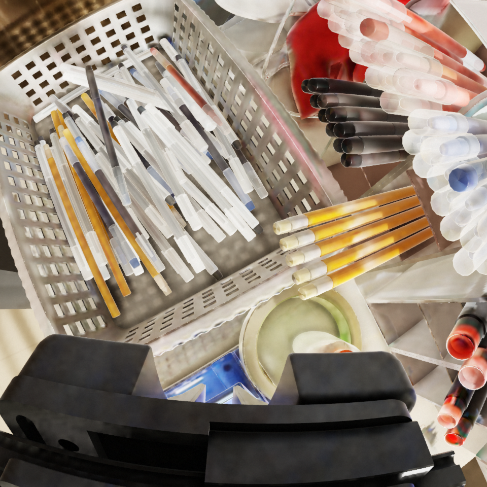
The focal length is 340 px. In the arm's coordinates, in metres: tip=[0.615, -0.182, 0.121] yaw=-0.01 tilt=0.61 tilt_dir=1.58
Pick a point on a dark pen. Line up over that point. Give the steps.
Dark pen: pixel (96, 200)
Going straight down, the gripper lands at: (223, 357)
Error right in the picture ≈ -0.111 m
Error up in the picture ≈ 0.120 m
Picture right, in the arm's axes = (cos(yaw), sin(yaw)) = (cos(-0.01), sin(-0.01)) = (1.000, -0.010)
Picture up, in the arm's axes = (-sin(yaw), cos(yaw)) = (0.010, 1.000)
Move = error right × picture right + error up × picture up = -0.111 × (1.000, -0.010) + 0.120 × (0.010, 1.000) = (-0.110, 0.121) m
Target = tip + move = (0.615, -0.182) + (-0.110, 0.121) = (0.505, -0.061) m
Distance to move = √((-0.110)² + 0.121²) = 0.164 m
Lined up before moving (within 0.02 m)? 0.164 ≥ 0.02, so no
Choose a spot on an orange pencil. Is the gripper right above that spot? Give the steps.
Orange pencil: pixel (317, 289)
Going straight down, the gripper lands at: (223, 357)
Error right in the picture ≈ 0.042 m
Error up in the picture ≈ 0.051 m
Picture right, in the arm's axes = (cos(yaw), sin(yaw)) = (cos(-0.01), sin(-0.01)) = (1.000, -0.010)
Picture up, in the arm's axes = (-sin(yaw), cos(yaw)) = (0.010, 1.000)
Move = error right × picture right + error up × picture up = 0.042 × (1.000, -0.010) + 0.051 × (0.010, 1.000) = (0.043, 0.051) m
Target = tip + move = (0.615, -0.182) + (0.043, 0.051) = (0.658, -0.131) m
Distance to move = √(0.043² + 0.051²) = 0.067 m
Lined up (within 0.02 m)? 0.067 ≥ 0.02, so no
